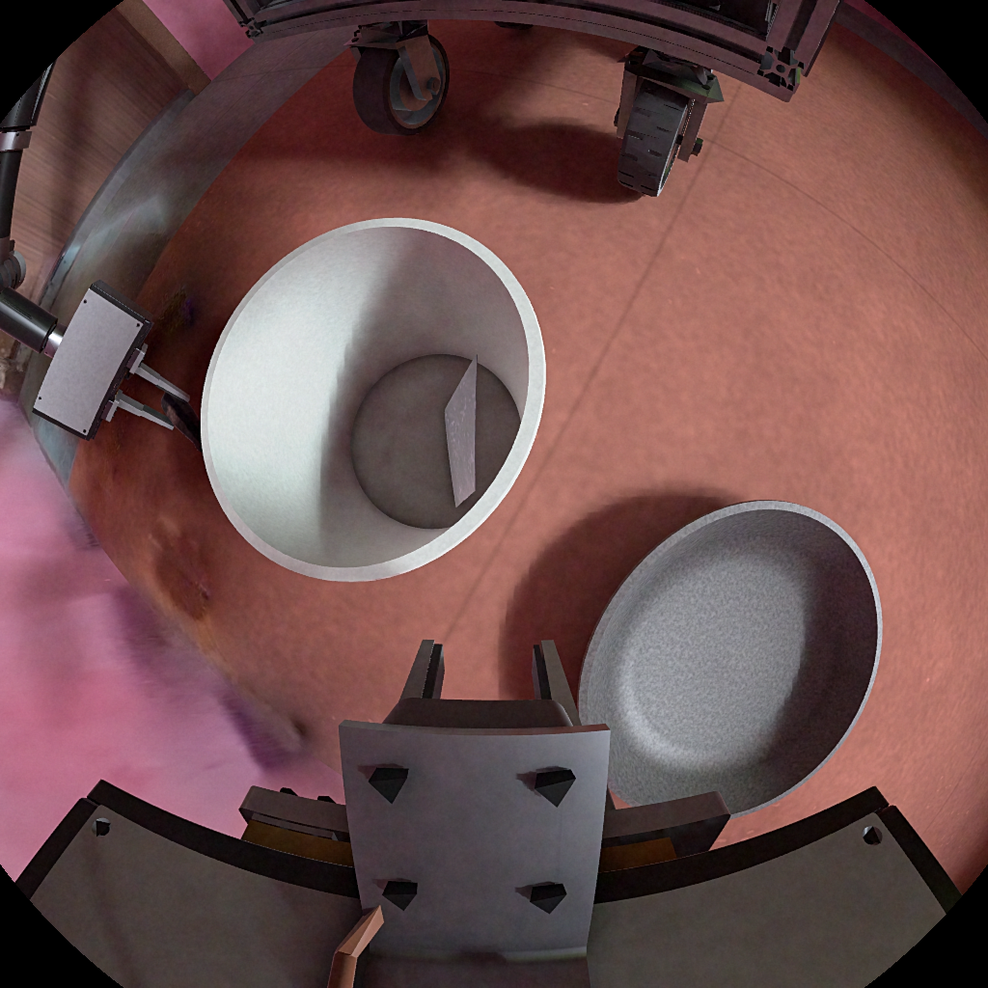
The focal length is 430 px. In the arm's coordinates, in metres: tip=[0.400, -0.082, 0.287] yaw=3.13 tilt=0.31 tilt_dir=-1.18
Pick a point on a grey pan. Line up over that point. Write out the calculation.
Grey pan: pixel (715, 692)
Going straight down, the gripper lands at: (524, 568)
Error right in the picture ~ 0.193 m
Error up in the picture ~ -0.129 m
Picture right, in the arm's axes = (cos(yaw), sin(yaw)) = (cos(3.13), sin(3.13)) = (-1.000, 0.012)
Picture up, in the arm's axes = (-sin(yaw), cos(yaw)) = (-0.012, -1.000)
Move = error right * picture right + error up * picture up = 0.193 * (-1.000, 0.012) + (-0.129) * (-0.012, -1.000) = (-0.191, 0.131) m
Target = tip + move = (0.400, -0.082) + (-0.191, 0.131) = (0.209, 0.049) m
Distance to move = sqrt((-0.191)**2 + 0.131**2) = 0.232 m
Lined up already (within 0.02 m)? 0.232 >= 0.02, so no
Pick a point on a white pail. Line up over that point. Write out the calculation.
White pail: pixel (331, 397)
Going straight down, the gripper lands at: (524, 568)
Error right in the picture ~ -0.170 m
Error up in the picture ~ 0.153 m
Picture right, in the arm's axes = (cos(yaw), sin(yaw)) = (cos(3.13), sin(3.13)) = (-1.000, 0.012)
Picture up, in the arm's axes = (-sin(yaw), cos(yaw)) = (-0.012, -1.000)
Move = error right * picture right + error up * picture up = -0.170 * (-1.000, 0.012) + 0.153 * (-0.012, -1.000) = (0.168, -0.155) m
Target = tip + move = (0.400, -0.082) + (0.168, -0.155) = (0.568, -0.237) m
Distance to move = sqrt(0.168**2 + (-0.155)**2) = 0.229 m
Lined up already (within 0.02 m)? 0.229 >= 0.02, so no
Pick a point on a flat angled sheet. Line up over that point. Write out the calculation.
Flat angled sheet: pixel (465, 393)
Going straight down, the gripper lands at: (524, 568)
Error right in the picture ~ -0.039 m
Error up in the picture ~ 0.138 m
Picture right, in the arm's axes = (cos(yaw), sin(yaw)) = (cos(3.13), sin(3.13)) = (-1.000, 0.012)
Picture up, in the arm's axes = (-sin(yaw), cos(yaw)) = (-0.012, -1.000)
Move = error right * picture right + error up * picture up = -0.039 * (-1.000, 0.012) + 0.138 * (-0.012, -1.000) = (0.037, -0.138) m
Target = tip + move = (0.400, -0.082) + (0.037, -0.138) = (0.437, -0.220) m
Distance to move = sqrt(0.037**2 + (-0.138)**2) = 0.143 m
Lined up already (within 0.02 m)? 0.143 >= 0.02, so no
